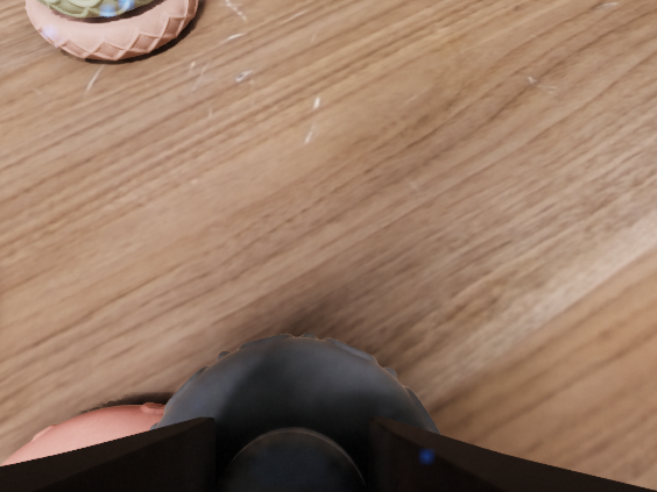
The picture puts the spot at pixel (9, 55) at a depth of 0.159m.
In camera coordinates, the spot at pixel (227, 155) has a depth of 0.148m.
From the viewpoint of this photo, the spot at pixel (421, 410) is 0.078m away.
